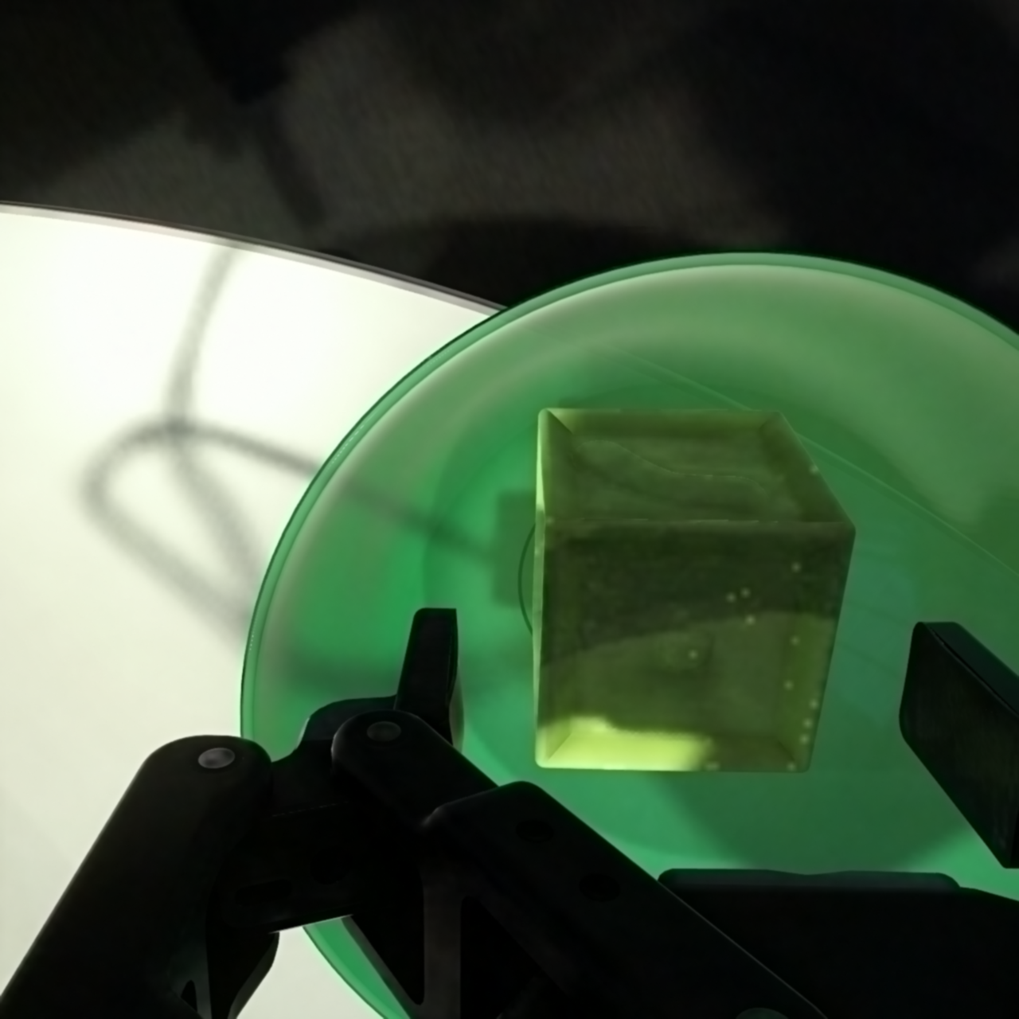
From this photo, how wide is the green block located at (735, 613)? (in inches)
From the image, the width of the green block located at (735, 613) is estimated at 2.1in.
